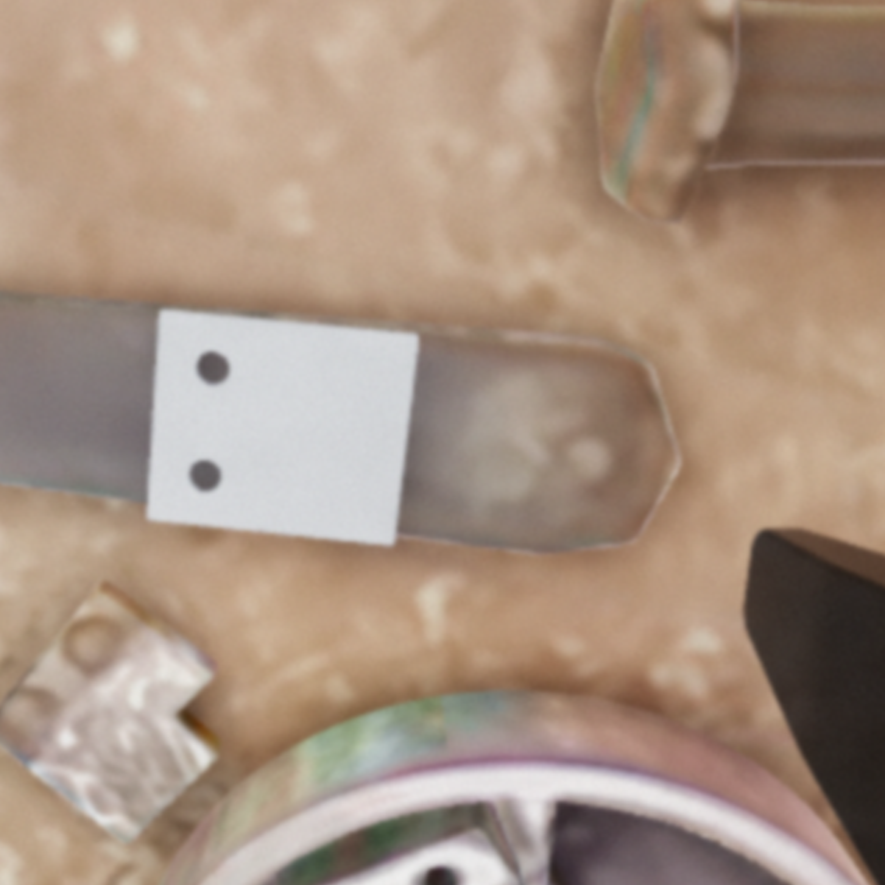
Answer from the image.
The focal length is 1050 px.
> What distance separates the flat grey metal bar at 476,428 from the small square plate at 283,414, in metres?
0.032
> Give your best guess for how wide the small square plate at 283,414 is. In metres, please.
0.042
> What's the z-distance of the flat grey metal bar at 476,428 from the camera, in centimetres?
17.5
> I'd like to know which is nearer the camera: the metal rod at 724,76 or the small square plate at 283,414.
metal rod
